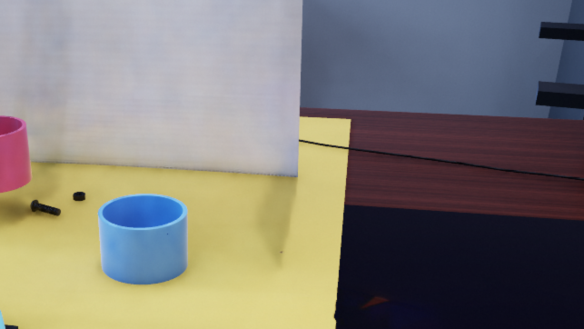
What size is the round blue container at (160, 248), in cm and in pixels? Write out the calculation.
Actual size: about 7.9 cm
Edges: (100, 239), (187, 239)
Apparent size = 187 - 100 = 87 px
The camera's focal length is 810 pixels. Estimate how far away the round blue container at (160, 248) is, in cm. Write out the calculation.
Distance from the camera = focal length * actual size / apparent size = 810 * 7.9 / 87 = 73.6 cm
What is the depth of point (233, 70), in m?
0.904
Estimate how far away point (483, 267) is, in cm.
74.0
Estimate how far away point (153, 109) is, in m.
0.944
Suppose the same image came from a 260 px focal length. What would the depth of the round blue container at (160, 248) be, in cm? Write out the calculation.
Distance from the camera = focal length * actual size / apparent size = 260 * 7.9 / 87 = 23.6 cm
